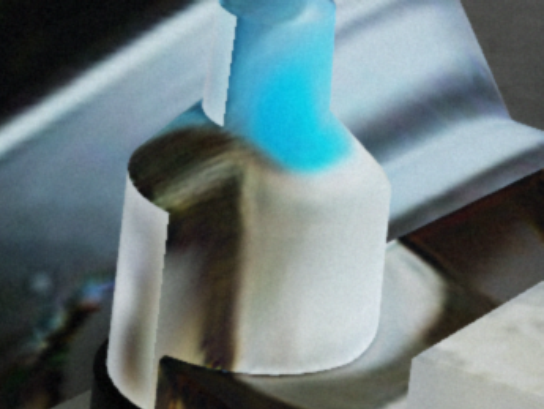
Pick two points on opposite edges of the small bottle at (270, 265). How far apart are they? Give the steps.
True size ≈ 5.0 cm
Opposite edges: (118, 250), (382, 276)
Size in pixels = √((382 - 118)² + (276 - 250)²) = 265 px
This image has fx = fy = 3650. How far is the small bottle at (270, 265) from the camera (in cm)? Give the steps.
Depth = focal length · true size / size in pixels = 3650 · 5.0 / 265 = 68.9 cm
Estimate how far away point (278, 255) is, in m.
0.67
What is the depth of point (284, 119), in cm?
67.4
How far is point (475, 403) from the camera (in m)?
0.65
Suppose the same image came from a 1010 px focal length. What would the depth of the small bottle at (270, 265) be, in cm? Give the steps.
Depth = focal length · true size / size in pixels = 1010 · 5.0 / 265 = 19.1 cm
